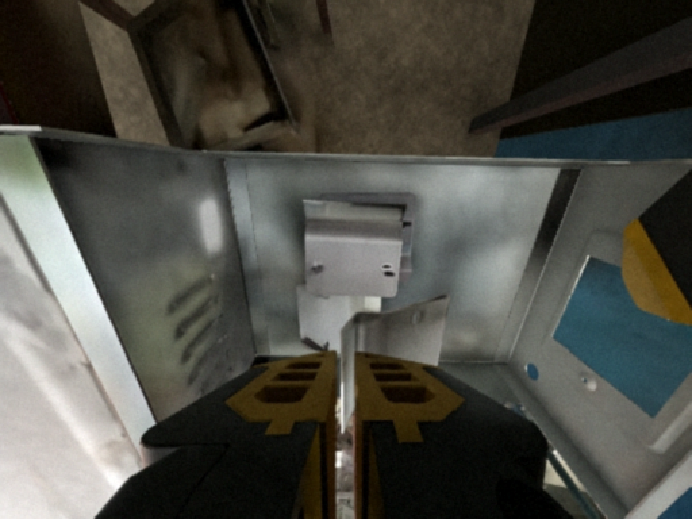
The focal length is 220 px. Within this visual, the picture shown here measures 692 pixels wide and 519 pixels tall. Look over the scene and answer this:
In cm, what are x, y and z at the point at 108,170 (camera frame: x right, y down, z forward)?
(-7.3, -2.7, 6.7)

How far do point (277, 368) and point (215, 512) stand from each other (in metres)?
0.047

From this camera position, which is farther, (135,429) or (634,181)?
(634,181)

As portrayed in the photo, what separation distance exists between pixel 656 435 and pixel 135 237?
0.731ft

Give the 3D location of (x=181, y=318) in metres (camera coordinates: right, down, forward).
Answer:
(-0.074, 0.027, 0.099)

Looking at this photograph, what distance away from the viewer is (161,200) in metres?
0.087

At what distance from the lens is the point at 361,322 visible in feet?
0.313

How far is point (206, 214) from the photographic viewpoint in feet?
0.374

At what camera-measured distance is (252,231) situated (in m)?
0.145

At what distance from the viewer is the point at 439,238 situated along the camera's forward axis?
145 mm

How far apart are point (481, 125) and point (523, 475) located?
87.3 centimetres

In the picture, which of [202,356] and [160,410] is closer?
[160,410]

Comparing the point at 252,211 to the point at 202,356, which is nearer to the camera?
the point at 202,356

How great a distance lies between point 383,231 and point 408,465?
0.385 ft

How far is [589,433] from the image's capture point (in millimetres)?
120

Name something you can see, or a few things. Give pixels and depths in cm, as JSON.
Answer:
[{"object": "bent metal plate", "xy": [331, 241], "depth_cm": 13.6}]

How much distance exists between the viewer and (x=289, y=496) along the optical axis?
0.021 metres

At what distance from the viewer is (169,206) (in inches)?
3.57
